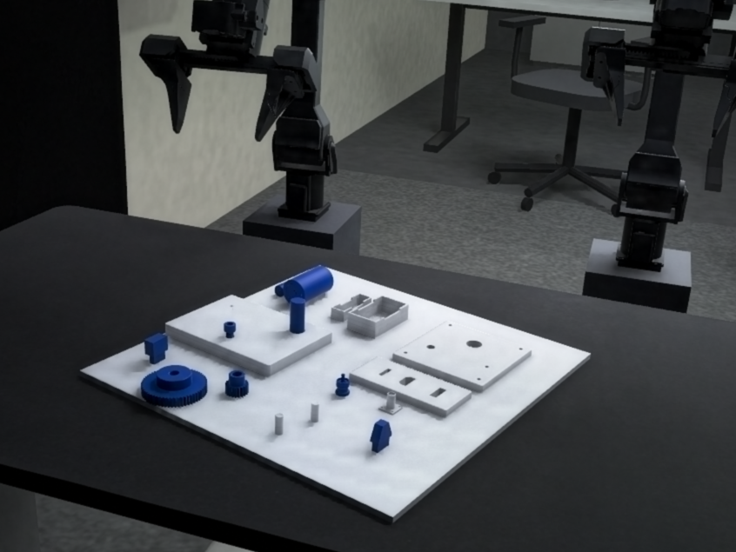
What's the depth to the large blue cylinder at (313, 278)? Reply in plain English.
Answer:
The range from the camera to the large blue cylinder at (313, 278) is 1171 mm.
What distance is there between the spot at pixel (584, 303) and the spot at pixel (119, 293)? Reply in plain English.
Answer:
The vector from the spot at pixel (584, 303) to the spot at pixel (119, 293) has a length of 568 mm.
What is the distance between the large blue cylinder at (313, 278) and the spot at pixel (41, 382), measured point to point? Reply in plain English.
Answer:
Measured point to point, the large blue cylinder at (313, 278) and the spot at pixel (41, 382) are 333 mm apart.
